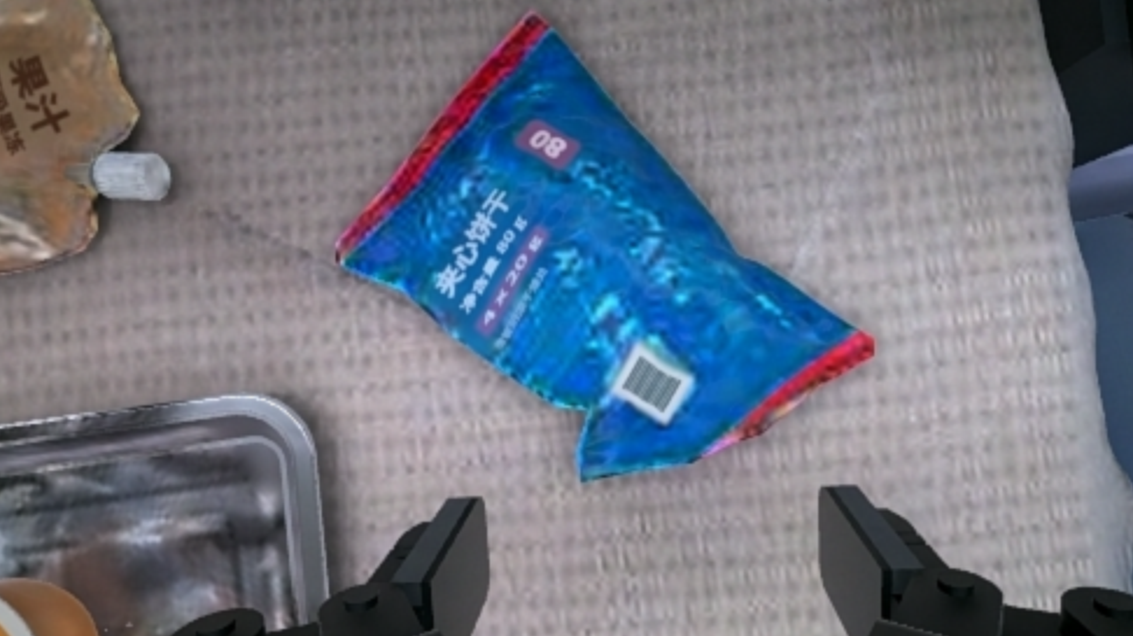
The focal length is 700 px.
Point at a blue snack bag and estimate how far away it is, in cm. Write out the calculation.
Position in the image: (614, 311)
Edges: (428, 130), (764, 430)
Span in the image = sqrt((764 - 428)**2 + (430 - 130)**2) = 450 px
Actual span ~ 17.9 cm
Distance from the camera = focal length * actual span / span in the image = 700 * 17.9 / 450 = 27.8 cm
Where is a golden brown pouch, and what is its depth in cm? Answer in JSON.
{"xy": [22, 68], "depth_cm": 28.9}
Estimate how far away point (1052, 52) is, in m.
0.323
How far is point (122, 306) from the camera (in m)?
0.298
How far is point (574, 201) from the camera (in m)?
0.260
